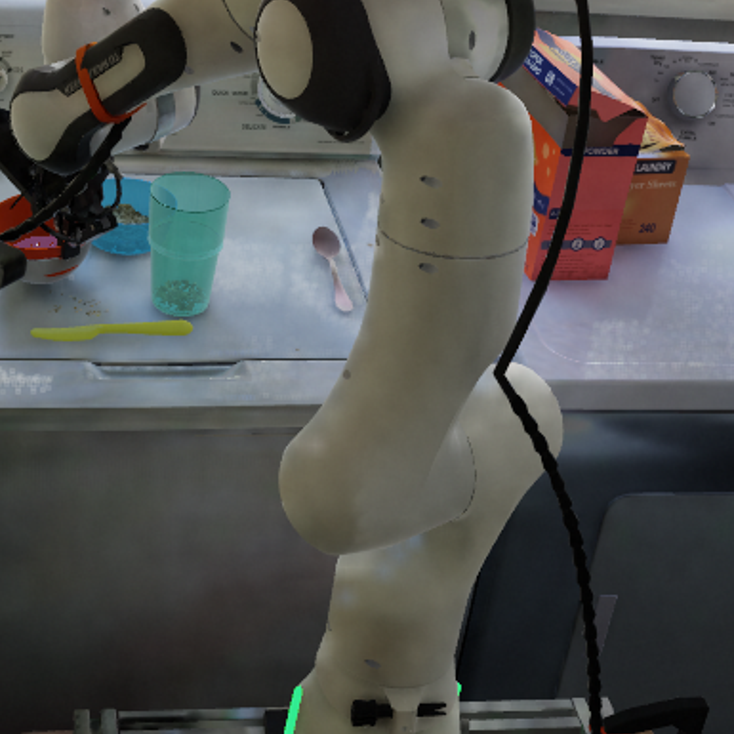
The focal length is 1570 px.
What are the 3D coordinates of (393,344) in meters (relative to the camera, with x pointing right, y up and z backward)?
(0.019, 0.017, -1.130)

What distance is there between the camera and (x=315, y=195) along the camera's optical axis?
203.0 centimetres

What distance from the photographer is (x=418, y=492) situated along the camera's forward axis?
3.776 feet

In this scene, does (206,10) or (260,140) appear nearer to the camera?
(206,10)

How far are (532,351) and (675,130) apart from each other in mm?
586

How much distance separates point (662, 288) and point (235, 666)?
2.268 ft

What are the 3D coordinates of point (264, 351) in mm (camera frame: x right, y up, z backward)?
(-112, 17, -1701)

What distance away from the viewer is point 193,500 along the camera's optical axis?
1.67 metres

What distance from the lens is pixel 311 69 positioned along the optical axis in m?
1.06

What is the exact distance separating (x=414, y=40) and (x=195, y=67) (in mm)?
245

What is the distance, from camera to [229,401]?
5.309ft

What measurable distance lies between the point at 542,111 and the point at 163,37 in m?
0.74

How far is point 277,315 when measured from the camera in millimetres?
1759

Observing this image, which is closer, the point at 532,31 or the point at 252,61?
the point at 532,31

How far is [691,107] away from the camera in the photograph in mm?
2186

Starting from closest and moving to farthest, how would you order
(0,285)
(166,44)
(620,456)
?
(166,44)
(0,285)
(620,456)

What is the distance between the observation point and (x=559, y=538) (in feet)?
6.07
